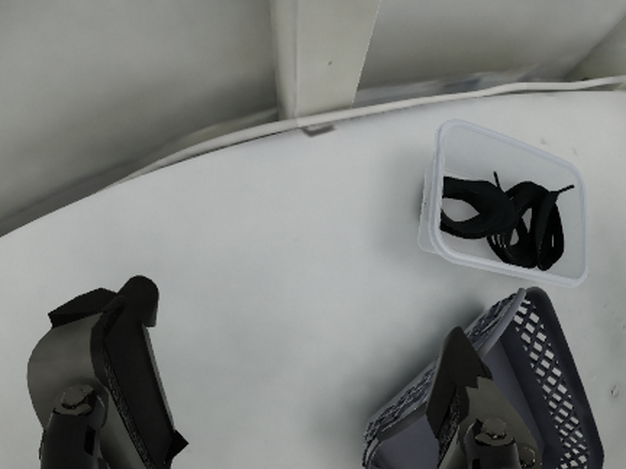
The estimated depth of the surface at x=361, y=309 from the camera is 22.5 centimeters.
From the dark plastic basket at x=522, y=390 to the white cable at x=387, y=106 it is 25.8 centimeters.
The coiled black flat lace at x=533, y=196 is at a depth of 23.3 centimeters.
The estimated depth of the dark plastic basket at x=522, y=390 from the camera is 21.2 centimeters.
